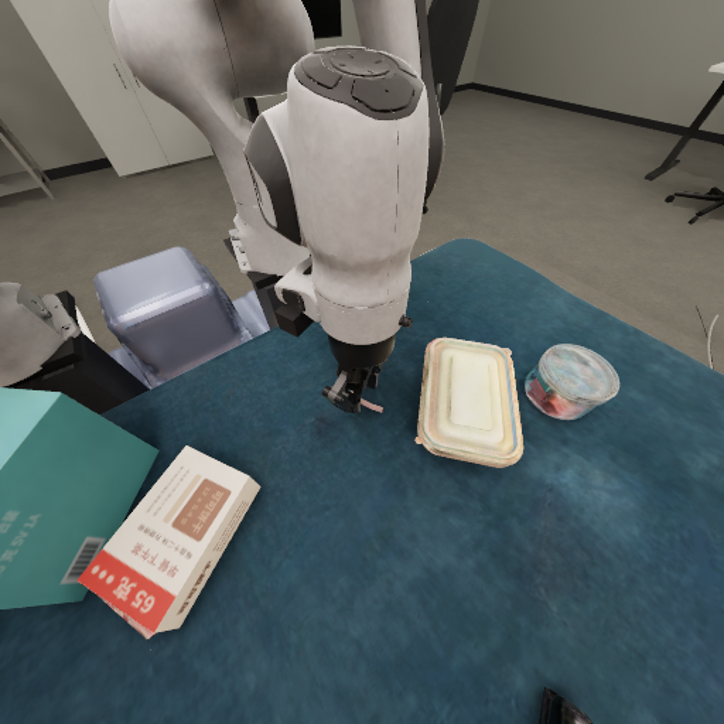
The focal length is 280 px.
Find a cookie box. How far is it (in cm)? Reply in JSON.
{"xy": [177, 569], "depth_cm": 28.1}
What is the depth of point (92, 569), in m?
0.281
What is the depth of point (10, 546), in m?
0.238
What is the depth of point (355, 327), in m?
0.241
